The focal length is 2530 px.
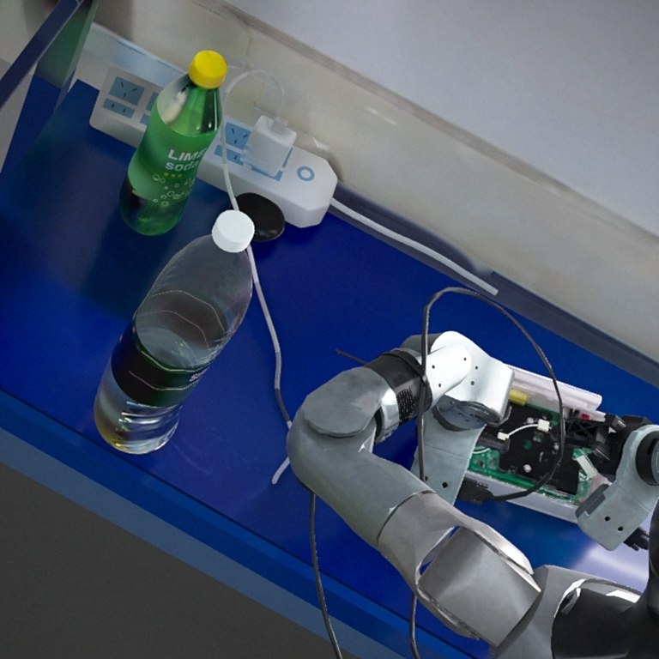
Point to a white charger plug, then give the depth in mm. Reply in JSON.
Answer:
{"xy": [261, 143], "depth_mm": 2433}

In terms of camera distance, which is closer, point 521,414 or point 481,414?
point 481,414

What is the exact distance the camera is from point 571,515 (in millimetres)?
2383

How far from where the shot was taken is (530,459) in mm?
2400

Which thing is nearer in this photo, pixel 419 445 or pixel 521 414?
pixel 419 445

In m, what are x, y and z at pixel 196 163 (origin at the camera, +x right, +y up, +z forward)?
(-0.123, 0.154, 2.344)

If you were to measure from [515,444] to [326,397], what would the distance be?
364 millimetres

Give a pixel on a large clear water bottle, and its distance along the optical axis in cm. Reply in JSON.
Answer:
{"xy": [142, 383], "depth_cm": 219.7}

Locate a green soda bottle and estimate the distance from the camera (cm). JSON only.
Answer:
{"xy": [160, 205], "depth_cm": 237.7}

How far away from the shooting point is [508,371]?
7.232 ft

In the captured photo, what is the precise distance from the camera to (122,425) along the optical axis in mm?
2253

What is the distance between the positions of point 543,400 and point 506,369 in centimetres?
24.2

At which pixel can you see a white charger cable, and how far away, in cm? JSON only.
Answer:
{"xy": [267, 74], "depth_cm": 239.2}

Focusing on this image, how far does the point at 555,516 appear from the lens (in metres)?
2.389

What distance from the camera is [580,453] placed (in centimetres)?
242.8

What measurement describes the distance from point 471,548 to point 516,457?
17.34 inches

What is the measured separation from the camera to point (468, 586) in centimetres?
195.6

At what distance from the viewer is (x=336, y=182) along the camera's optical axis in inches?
97.91

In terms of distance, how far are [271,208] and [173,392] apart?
31.5 cm

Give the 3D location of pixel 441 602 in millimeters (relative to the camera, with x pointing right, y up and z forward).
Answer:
(87, -211, 1961)

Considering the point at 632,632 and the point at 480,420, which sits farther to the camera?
the point at 480,420
